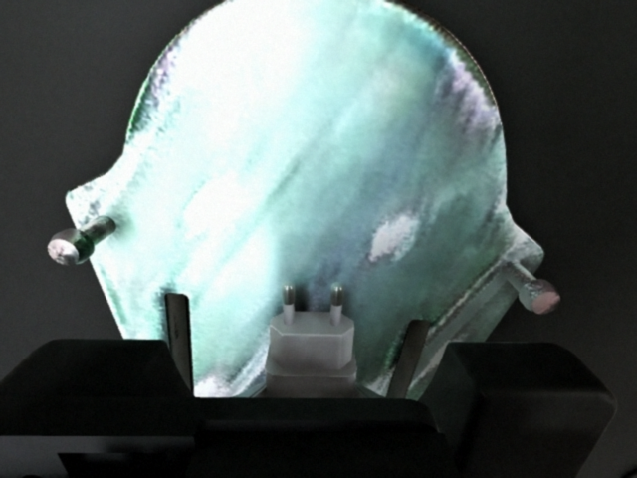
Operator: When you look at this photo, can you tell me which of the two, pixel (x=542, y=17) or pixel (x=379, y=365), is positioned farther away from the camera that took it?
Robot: pixel (x=379, y=365)
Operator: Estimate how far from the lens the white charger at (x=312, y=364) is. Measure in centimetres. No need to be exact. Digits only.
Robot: 13
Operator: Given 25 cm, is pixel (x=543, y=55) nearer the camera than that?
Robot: Yes.
